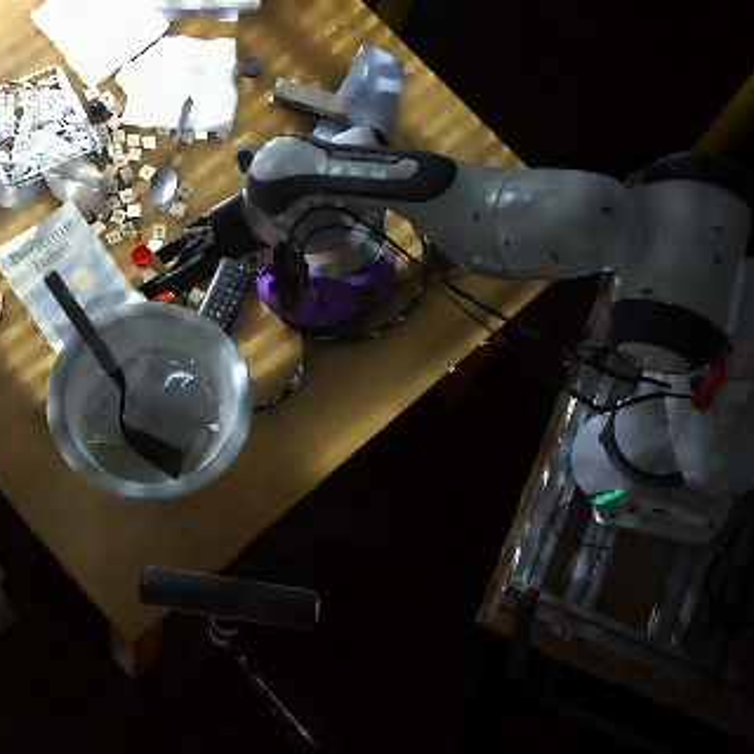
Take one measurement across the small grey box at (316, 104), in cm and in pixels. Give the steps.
True span ~ 11.6 cm
Edge pixels: (273, 92), (348, 113)
Apparent span = sqrt((348 - 273)**2 + (113 - 92)**2) = 78 px
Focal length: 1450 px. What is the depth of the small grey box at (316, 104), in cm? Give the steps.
Depth = focal length * true span / apparent span = 1450 * 11.6 / 78 = 215.6 cm
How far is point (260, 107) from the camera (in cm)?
218.3
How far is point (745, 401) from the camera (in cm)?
153.2
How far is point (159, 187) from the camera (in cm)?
213.2
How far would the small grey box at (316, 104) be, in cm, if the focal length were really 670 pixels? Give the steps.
Depth = focal length * true span / apparent span = 670 * 11.6 / 78 = 99.6 cm
